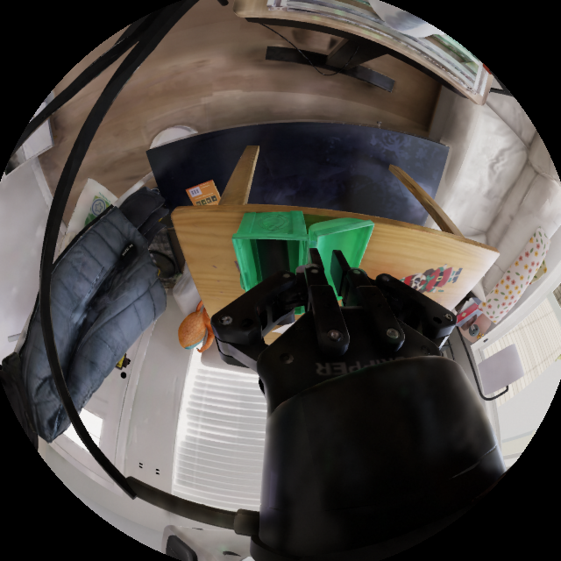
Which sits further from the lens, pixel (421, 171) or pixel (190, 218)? pixel (421, 171)
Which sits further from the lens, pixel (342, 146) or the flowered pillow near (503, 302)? the flowered pillow near (503, 302)
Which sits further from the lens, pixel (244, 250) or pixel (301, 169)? pixel (301, 169)
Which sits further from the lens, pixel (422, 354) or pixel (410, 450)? pixel (422, 354)
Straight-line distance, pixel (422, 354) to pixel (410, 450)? roughly 60 millimetres
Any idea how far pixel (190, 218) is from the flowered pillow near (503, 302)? roughly 1634 millimetres
